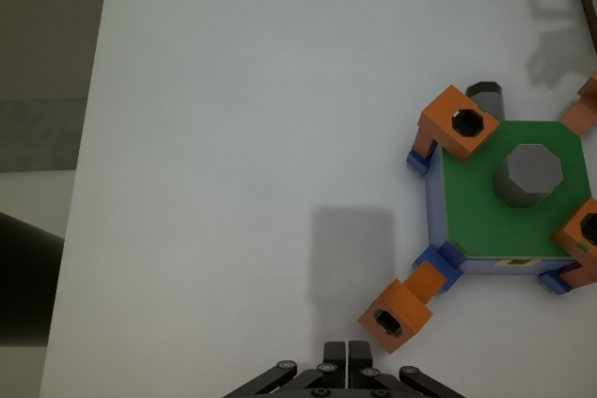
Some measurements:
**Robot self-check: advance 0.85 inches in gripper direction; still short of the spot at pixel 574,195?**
yep

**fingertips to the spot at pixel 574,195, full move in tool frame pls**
right by 4.3 inches, up by 2.4 inches, forward by 1.7 inches

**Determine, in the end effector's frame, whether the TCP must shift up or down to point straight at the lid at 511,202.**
up

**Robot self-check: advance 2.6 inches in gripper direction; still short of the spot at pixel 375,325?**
nope

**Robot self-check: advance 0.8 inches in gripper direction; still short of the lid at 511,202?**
yep

